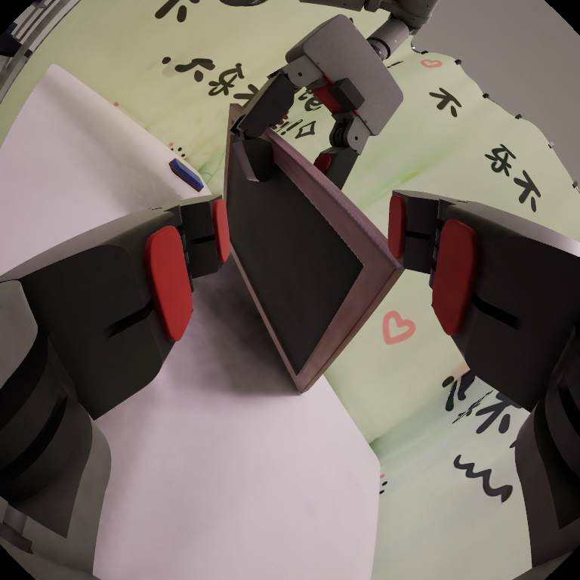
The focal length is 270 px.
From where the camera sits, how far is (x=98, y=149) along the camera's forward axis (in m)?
0.29

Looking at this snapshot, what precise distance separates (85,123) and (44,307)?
465 mm

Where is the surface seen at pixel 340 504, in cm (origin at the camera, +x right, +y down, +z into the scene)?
(6.7, 28.2, 26.6)

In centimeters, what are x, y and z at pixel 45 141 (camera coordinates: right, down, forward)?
(-28.6, -17.4, 18.1)

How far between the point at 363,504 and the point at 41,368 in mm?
452

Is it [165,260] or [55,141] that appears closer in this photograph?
[165,260]

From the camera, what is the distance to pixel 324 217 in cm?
23.4

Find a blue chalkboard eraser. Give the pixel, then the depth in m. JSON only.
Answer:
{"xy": [188, 178], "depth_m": 0.589}

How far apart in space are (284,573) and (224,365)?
0.23m

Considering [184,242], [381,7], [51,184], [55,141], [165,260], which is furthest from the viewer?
[381,7]

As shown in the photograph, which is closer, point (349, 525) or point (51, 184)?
point (51, 184)

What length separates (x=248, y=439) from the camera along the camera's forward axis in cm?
23.0

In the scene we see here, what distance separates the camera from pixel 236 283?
1.573 feet

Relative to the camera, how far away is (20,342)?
2.5 centimetres

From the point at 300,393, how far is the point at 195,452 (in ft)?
0.84

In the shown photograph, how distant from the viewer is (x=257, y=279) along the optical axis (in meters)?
0.46

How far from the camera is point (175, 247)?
0.262 feet

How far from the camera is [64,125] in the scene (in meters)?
0.23
